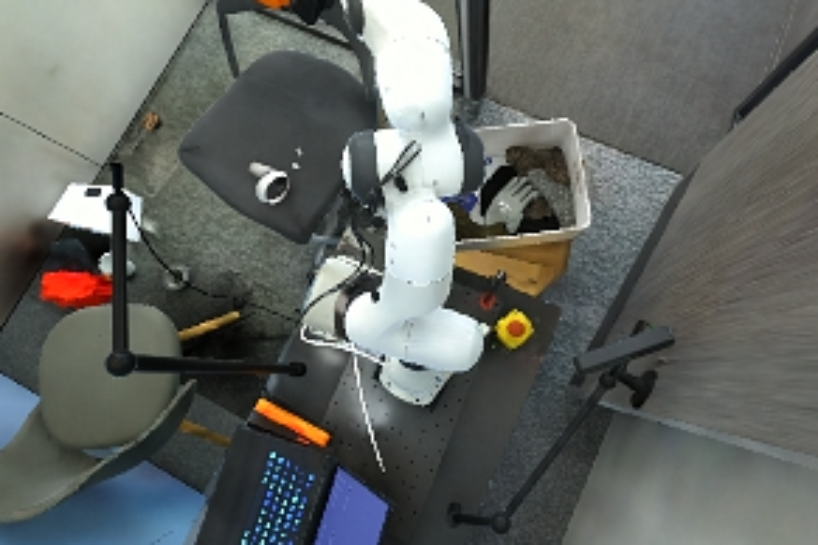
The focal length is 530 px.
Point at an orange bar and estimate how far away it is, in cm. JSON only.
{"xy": [265, 405], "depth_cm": 124.7}
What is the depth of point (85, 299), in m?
2.153
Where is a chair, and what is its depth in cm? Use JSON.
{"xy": [111, 408], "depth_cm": 164.2}
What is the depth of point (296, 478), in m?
1.170
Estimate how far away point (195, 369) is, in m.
0.836
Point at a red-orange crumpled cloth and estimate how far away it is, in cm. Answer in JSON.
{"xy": [102, 293], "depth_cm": 215.4}
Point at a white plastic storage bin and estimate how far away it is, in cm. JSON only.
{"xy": [498, 139], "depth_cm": 141.8}
